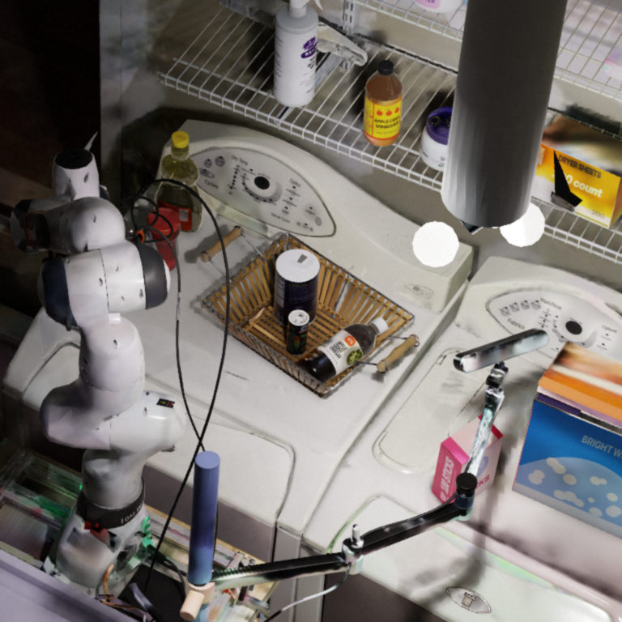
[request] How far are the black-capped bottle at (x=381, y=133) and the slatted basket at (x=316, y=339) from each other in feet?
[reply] 1.4 feet
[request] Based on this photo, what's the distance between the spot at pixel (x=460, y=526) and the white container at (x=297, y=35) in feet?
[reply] 3.2 feet
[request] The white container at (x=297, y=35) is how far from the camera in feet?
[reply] 14.6 feet
